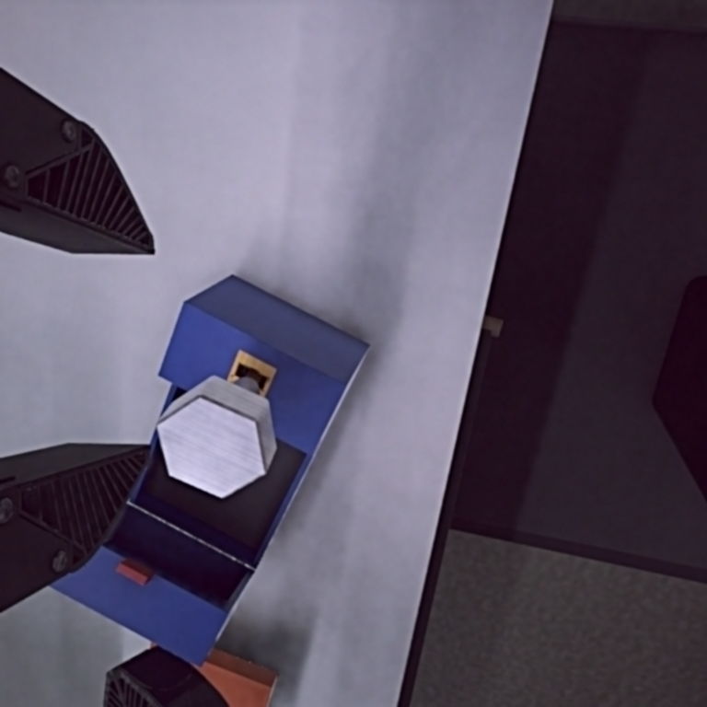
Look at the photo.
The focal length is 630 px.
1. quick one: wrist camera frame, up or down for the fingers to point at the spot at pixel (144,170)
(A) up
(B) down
(A)
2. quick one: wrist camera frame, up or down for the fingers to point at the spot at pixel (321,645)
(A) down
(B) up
(A)
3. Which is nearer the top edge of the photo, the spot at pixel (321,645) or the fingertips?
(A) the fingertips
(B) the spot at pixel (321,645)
(A)
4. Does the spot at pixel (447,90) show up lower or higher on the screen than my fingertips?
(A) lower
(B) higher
(B)
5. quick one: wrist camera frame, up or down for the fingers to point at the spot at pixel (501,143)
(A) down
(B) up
(B)
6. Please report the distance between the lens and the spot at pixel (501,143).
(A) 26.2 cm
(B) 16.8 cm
(A)
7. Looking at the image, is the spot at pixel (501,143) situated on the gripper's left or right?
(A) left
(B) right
(B)
